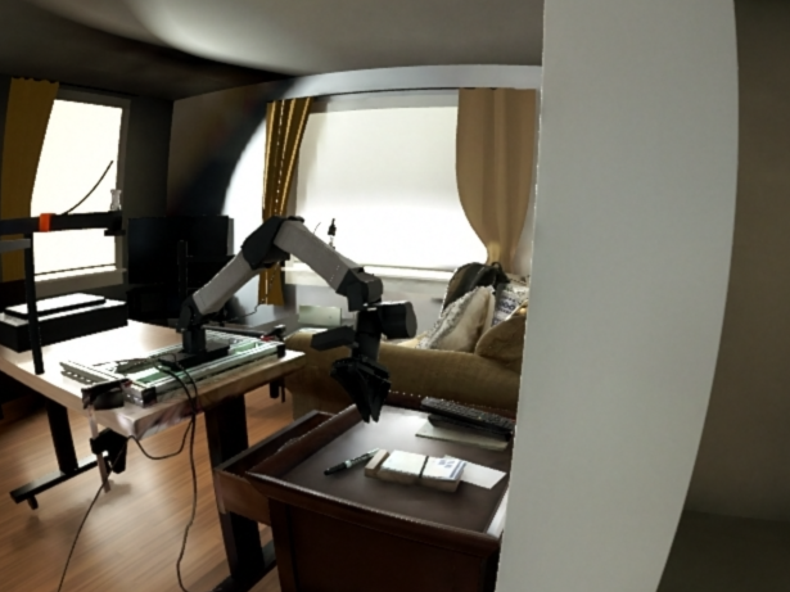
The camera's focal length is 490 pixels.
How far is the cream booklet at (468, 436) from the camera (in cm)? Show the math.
True span: about 19.1 cm
Endpoints: (420, 428), (507, 443)
Apparent span = sqrt((507 - 420)^2 + (443 - 428)^2) = 88 px
Distance from the camera = focal length * true span / apparent span = 490 * 19.1 / 88 = 106.4 cm
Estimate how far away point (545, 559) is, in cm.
40.0
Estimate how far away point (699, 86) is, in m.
0.28
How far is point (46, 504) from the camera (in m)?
1.50
